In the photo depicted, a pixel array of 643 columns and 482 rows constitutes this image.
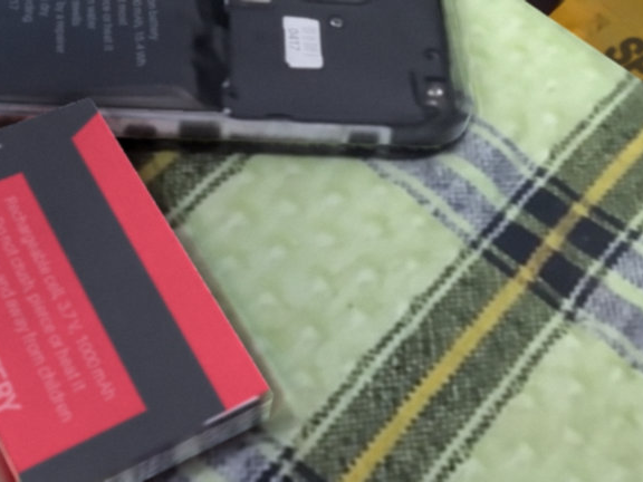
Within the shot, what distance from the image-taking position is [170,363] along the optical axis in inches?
8.38

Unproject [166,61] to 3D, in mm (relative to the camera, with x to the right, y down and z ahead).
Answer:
(-31, -36, 253)

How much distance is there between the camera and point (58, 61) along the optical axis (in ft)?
0.818

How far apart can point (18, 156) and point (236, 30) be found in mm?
56

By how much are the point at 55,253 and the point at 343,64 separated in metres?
0.076

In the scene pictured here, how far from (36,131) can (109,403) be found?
0.056 metres

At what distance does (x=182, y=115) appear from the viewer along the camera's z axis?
0.246m

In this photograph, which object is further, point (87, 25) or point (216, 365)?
point (87, 25)

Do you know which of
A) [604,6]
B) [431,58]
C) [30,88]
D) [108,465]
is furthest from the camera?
[604,6]

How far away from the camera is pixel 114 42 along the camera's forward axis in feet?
0.832

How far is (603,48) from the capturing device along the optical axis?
574 mm

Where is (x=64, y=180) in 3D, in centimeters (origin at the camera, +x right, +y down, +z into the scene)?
(-4.6, -1.1, 22.8)

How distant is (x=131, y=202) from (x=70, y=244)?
0.54 inches

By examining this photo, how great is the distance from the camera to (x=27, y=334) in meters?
0.211

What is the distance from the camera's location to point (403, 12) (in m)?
0.272

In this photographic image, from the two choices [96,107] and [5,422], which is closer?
[5,422]

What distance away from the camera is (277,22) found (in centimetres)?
26.3

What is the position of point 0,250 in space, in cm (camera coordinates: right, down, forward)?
(-5.6, 0.2, 21.9)

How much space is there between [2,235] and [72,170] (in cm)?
1.8

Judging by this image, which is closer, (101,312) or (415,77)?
(101,312)

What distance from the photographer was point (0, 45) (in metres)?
0.249

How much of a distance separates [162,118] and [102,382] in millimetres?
60

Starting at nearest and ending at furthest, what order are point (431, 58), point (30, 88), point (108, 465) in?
point (108, 465)
point (30, 88)
point (431, 58)
